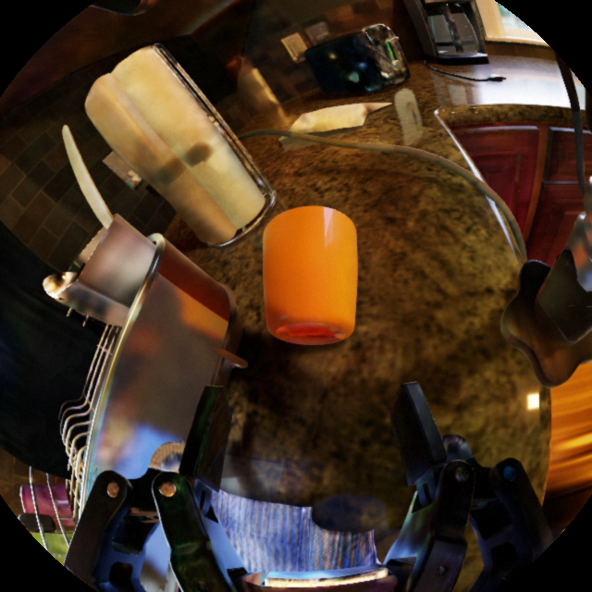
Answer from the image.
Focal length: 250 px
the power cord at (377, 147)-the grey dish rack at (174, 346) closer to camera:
The grey dish rack
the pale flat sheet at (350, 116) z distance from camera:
14.9 inches
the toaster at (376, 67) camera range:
14.5 inches
